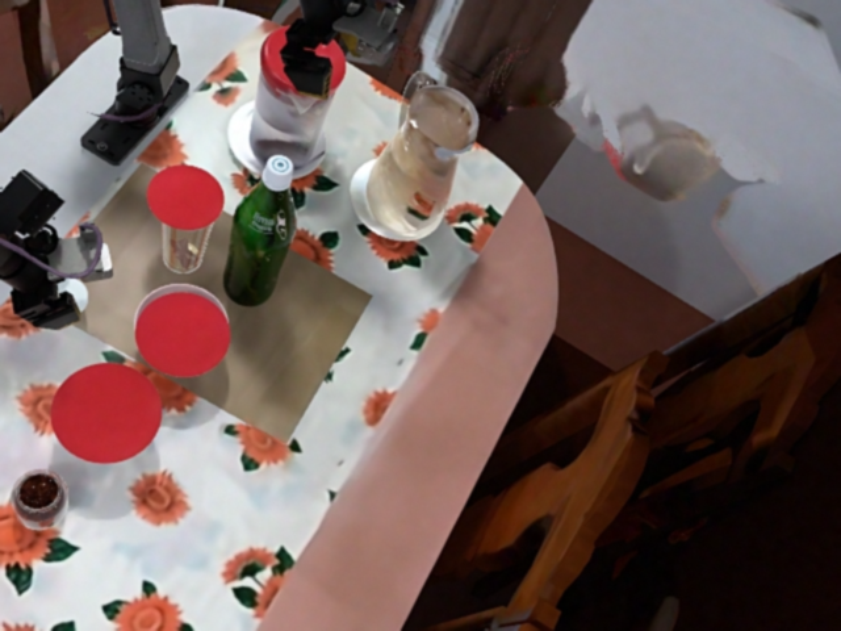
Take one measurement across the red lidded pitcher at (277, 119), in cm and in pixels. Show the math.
Real size ~ 10.6 cm
Endpoints: (253, 112), (320, 132)
Size in the image = sqrt((320 - 253)**2 + (132 - 112)**2) = 70 px
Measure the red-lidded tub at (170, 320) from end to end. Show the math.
Real size ~ 12.4 cm
Endpoints: (135, 334), (229, 334)
Size in the image = 229 - 135 = 94 px
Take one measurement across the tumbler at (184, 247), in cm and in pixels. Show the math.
Real size ~ 6.2 cm
Endpoints: (162, 247), (206, 247)
Size in the image = 206 - 162 = 44 px
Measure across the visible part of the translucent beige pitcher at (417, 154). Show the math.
Real size ~ 11.0 cm
Endpoints: (389, 142), (457, 171)
Size in the image = sqrt((457 - 389)**2 + (171 - 142)**2) = 74 px
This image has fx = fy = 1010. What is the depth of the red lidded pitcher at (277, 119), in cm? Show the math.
Distance from the camera = focal length * real size / size in the image = 1010 * 10.6 / 70 = 152.9 cm
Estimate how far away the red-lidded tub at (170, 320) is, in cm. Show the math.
Distance from the camera = focal length * real size / size in the image = 1010 * 12.4 / 94 = 133.2 cm
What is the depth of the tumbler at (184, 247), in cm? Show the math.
Distance from the camera = focal length * real size / size in the image = 1010 * 6.2 / 44 = 142.3 cm
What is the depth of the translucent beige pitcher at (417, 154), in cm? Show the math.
Distance from the camera = focal length * real size / size in the image = 1010 * 11.0 / 74 = 150.1 cm
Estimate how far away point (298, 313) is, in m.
1.513
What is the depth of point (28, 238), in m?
1.314
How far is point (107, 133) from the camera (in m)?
1.541
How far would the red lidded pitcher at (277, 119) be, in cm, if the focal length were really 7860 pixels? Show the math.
Distance from the camera = focal length * real size / size in the image = 7860 * 10.6 / 70 = 1190.2 cm
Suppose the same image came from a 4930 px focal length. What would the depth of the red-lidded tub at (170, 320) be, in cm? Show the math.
Distance from the camera = focal length * real size / size in the image = 4930 * 12.4 / 94 = 650.3 cm
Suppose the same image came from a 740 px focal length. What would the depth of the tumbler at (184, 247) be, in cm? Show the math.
Distance from the camera = focal length * real size / size in the image = 740 * 6.2 / 44 = 104.3 cm
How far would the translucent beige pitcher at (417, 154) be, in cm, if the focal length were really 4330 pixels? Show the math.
Distance from the camera = focal length * real size / size in the image = 4330 * 11.0 / 74 = 643.6 cm
